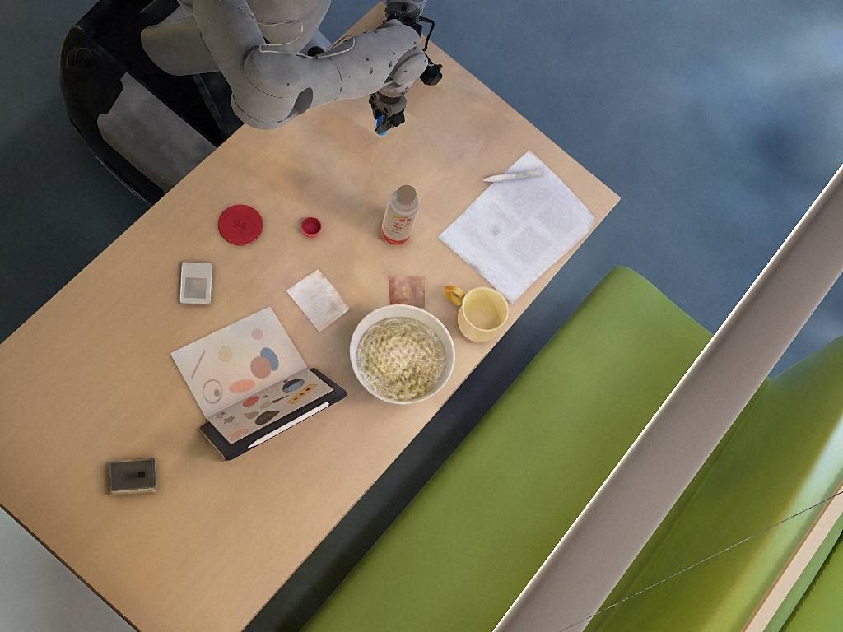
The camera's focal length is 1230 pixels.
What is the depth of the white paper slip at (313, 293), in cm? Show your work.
Actual size: about 10.8 cm
Edges: (302, 279), (334, 320)
Size in pixels = sqrt((334 - 302)^2 + (320 - 279)^2) = 52 px
Distance = focal length * actual size / size in pixels = 1230 * 10.8 / 52 = 255.5 cm
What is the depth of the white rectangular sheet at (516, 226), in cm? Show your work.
Actual size: about 21.7 cm
Edges: (483, 192), (553, 264)
Size in pixels = sqrt((553 - 483)^2 + (264 - 192)^2) = 100 px
Distance = focal length * actual size / size in pixels = 1230 * 21.7 / 100 = 266.9 cm
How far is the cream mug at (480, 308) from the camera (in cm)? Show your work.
Actual size: about 11.1 cm
Edges: (471, 288), (493, 338)
Size in pixels = sqrt((493 - 471)^2 + (338 - 288)^2) = 55 px
Distance = focal length * actual size / size in pixels = 1230 * 11.1 / 55 = 248.2 cm
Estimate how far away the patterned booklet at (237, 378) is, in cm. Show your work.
Actual size: about 22.3 cm
Edges: (195, 401), (296, 348)
Size in pixels = sqrt((296 - 195)^2 + (401 - 348)^2) = 114 px
Distance = focal length * actual size / size in pixels = 1230 * 22.3 / 114 = 240.6 cm
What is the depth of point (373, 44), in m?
2.14
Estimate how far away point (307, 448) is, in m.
2.39
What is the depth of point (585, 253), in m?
3.45
